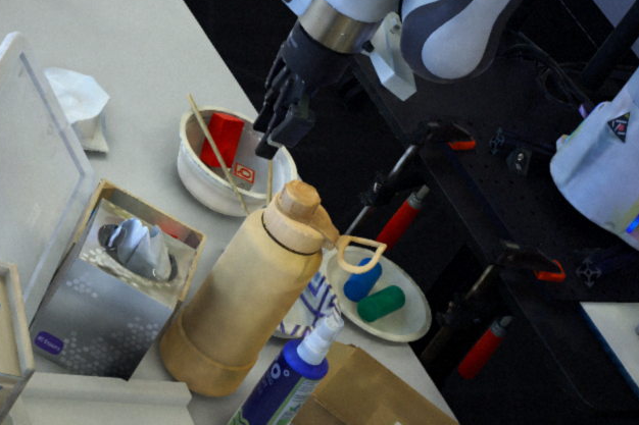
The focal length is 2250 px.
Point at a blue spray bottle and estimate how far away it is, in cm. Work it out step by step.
Position in the image: (293, 365)
Opposite edges: (262, 376), (302, 405)
Size in pixels = sqrt((302 - 262)**2 + (405 - 376)**2) = 49 px
True size ~ 5.0 cm
Depth = focal length * true size / size in pixels = 2250 * 5.0 / 49 = 229.6 cm
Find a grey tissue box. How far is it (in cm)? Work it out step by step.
Position in the image: (86, 317)
Opposite edges: (67, 370), (156, 224)
Size in pixels = sqrt((156 - 67)**2 + (370 - 224)**2) = 171 px
True size ~ 17.4 cm
Depth = focal length * true size / size in pixels = 2250 * 17.4 / 171 = 228.9 cm
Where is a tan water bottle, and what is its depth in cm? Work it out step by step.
Position in the image: (252, 291)
Opposite edges: (203, 281), (274, 331)
Size in pixels = sqrt((274 - 203)**2 + (331 - 281)**2) = 87 px
True size ~ 8.9 cm
Depth = focal length * true size / size in pixels = 2250 * 8.9 / 87 = 230.2 cm
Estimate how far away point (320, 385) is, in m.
2.38
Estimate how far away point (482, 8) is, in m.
2.31
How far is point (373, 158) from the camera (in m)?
4.37
